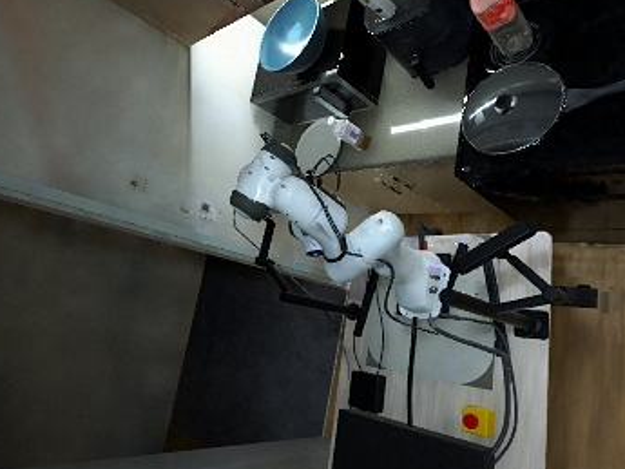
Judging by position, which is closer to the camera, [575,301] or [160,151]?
[160,151]

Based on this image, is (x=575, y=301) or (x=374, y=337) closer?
(x=374, y=337)

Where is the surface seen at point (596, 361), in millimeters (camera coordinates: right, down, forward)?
(1124, 504, 1795)

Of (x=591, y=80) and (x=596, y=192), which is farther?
(x=596, y=192)

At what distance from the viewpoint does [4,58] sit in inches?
48.23

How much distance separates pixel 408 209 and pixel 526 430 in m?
1.313

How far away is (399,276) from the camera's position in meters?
1.292

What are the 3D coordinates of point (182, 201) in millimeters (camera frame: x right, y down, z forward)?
(-500, -123, 1656)

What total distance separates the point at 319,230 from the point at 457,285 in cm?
56.2

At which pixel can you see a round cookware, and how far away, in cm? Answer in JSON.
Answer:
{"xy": [499, 102], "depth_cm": 121.4}

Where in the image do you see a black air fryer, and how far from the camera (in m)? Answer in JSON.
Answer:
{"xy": [433, 8], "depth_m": 1.329}

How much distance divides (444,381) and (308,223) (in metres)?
0.684

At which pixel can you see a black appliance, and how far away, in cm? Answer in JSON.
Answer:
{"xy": [455, 47], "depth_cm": 145.8}

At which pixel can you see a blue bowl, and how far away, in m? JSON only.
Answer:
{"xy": [285, 37], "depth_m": 1.692}

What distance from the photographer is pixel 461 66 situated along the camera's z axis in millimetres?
1532

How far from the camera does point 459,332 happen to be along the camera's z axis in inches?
53.84

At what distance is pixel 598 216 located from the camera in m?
1.517

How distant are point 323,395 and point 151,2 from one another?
2170mm

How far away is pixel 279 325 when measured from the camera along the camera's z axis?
2.988 metres

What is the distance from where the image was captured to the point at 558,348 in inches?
74.42

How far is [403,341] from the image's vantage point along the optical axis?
1482 mm
